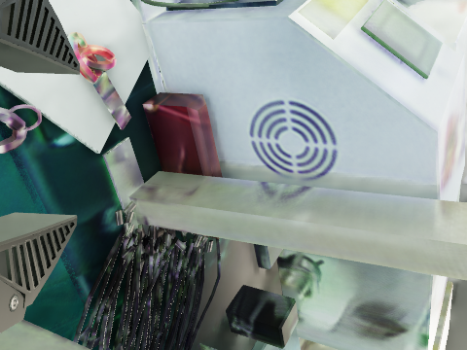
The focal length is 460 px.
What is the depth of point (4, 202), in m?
0.357
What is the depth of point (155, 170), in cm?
51.0
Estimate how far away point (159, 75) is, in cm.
48.0
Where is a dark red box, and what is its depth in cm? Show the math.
Position in the image: (187, 148)
Opposite edges: (172, 93), (190, 173)
Size in the image = √((190 − 172)² + (173 − 93)²) = 82 px
Real size ≈ 8.6 cm
Distance = focal length × real size / size in the image = 460 × 8.6 / 82 = 48.2 cm
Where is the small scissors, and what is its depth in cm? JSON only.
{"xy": [109, 95], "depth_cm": 41.7}
